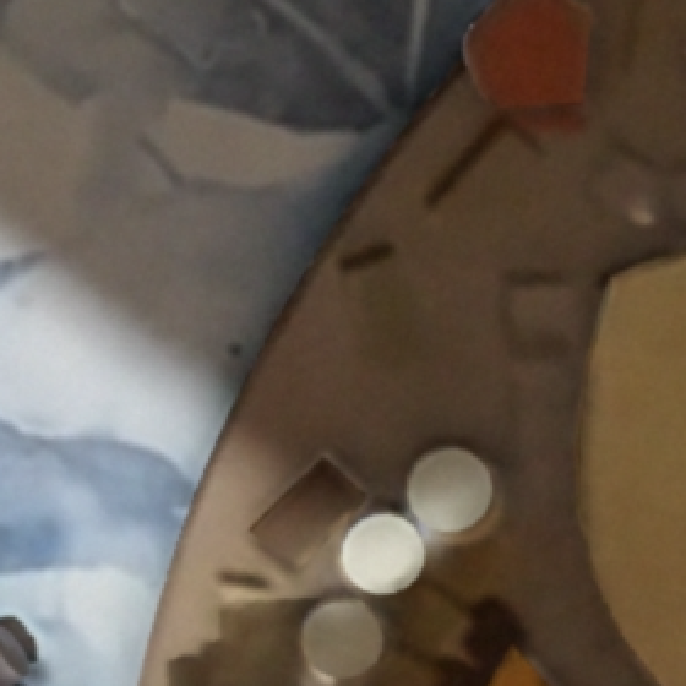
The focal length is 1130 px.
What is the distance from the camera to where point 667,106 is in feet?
0.670

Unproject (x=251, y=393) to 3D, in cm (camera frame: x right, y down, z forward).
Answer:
(-1.7, 0.9, 20.5)

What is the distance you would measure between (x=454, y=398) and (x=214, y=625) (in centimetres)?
6.2

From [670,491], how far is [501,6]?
3.50 inches

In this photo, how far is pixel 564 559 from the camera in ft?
0.693

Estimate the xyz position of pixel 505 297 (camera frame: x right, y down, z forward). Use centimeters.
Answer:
(2.9, -0.7, 20.6)

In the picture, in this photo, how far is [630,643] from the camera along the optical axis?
21.0 centimetres

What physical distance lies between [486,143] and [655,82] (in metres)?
0.030

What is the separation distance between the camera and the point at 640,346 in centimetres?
20.4

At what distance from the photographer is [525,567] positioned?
0.211 m

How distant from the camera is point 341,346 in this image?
0.205 m

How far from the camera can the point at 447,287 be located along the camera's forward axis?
0.673 ft

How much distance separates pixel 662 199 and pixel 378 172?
5.0 centimetres

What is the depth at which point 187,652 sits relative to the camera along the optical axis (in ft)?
0.687

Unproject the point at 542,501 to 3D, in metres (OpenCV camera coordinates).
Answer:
(0.037, 0.030, 0.210)

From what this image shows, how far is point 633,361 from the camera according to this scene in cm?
20.5
